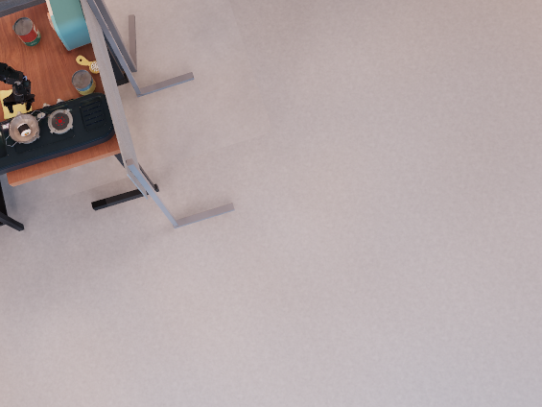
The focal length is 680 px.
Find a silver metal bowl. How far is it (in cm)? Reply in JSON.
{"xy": [14, 124], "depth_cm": 215.3}
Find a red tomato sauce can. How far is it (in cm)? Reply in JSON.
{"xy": [34, 36], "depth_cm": 223.7}
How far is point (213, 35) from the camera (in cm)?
297.4
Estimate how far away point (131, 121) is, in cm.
293.7
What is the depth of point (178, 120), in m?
2.905
